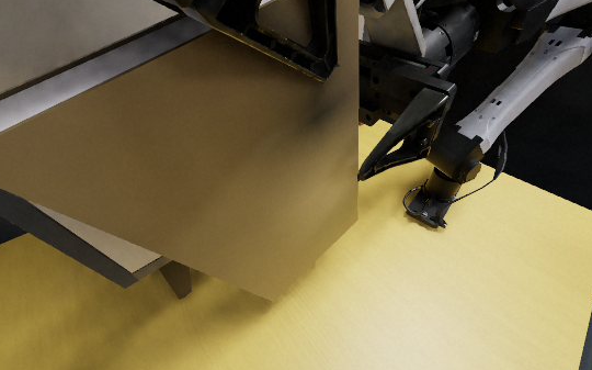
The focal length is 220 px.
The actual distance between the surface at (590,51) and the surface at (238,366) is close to 27 inches.
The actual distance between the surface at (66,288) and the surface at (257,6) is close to 22 inches.
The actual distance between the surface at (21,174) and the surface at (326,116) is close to 5 inches.
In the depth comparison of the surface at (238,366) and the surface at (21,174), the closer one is the surface at (21,174).
